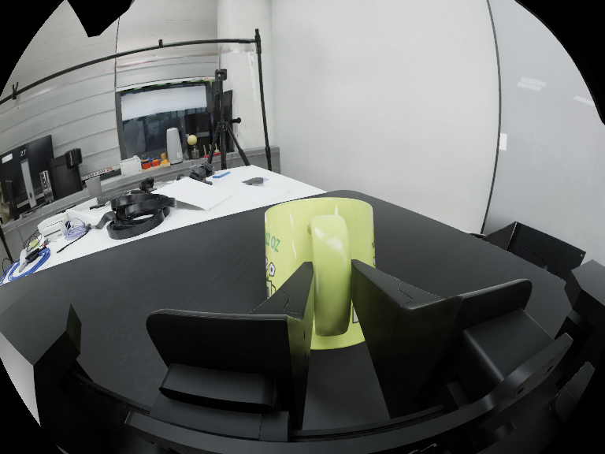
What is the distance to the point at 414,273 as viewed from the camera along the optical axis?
0.299m

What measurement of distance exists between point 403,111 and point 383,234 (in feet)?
3.340

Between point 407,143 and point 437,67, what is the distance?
0.476 m

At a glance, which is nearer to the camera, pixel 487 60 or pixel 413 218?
pixel 413 218

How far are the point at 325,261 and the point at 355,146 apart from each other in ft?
4.756

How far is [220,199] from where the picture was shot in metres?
0.715

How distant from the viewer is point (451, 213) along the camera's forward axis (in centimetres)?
105.5

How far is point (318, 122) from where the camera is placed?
61.27 inches

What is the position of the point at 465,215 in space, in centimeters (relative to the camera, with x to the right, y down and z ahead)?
(86.8, -6.1, 99.5)

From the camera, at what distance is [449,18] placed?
0.625 m

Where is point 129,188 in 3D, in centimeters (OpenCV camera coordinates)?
(-117.3, -25.9, 121.3)

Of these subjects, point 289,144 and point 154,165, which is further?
point 289,144

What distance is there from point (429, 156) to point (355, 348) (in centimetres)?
117.9

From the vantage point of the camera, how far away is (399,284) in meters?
0.072

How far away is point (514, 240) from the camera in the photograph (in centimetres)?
76.3

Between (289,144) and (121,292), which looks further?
(289,144)

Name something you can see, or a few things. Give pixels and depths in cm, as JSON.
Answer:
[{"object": "black strap roll", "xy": [127, 209], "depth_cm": 52.1}, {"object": "blue cable coil", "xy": [47, 254], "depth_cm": 37.7}, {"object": "white paper sheet", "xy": [206, 194], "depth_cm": 73.8}]

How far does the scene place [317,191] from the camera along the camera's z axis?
2.501ft
